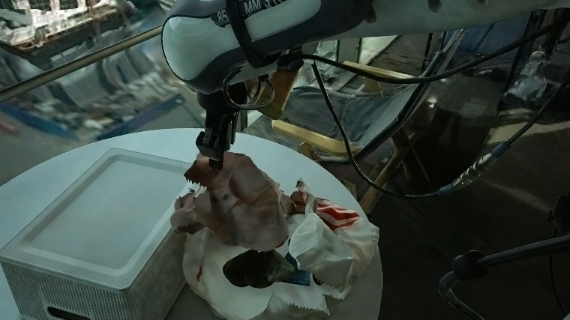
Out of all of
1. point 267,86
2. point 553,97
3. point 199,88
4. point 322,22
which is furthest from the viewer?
point 267,86

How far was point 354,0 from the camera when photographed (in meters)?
0.315

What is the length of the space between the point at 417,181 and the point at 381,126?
554 mm

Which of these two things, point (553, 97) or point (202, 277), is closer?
point (553, 97)

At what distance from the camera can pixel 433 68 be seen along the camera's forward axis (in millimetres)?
1413

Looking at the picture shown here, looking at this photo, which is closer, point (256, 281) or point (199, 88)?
point (199, 88)

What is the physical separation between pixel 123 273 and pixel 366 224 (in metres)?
0.520

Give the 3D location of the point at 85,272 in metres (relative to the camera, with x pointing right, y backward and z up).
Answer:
(-0.338, -0.765, -0.191)

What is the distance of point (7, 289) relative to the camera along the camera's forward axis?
92.3 centimetres

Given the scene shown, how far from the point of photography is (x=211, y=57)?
1.391ft

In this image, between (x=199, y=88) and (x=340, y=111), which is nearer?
(x=199, y=88)

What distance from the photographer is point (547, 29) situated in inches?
12.12

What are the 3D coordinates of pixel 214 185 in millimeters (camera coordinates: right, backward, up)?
(-118, -760, -43)

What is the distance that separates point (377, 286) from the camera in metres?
0.955

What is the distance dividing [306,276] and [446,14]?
0.722 m

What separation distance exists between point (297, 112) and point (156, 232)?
1569 mm

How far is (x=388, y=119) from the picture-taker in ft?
6.645

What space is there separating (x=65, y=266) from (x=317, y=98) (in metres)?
1.793

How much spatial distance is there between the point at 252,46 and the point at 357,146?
1586 millimetres

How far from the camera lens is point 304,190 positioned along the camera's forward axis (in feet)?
3.137

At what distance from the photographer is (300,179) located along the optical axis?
0.947m

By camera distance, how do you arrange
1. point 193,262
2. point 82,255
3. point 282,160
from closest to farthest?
point 82,255 → point 193,262 → point 282,160

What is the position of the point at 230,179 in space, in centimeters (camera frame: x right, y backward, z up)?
(-8.9, -73.5, -3.2)
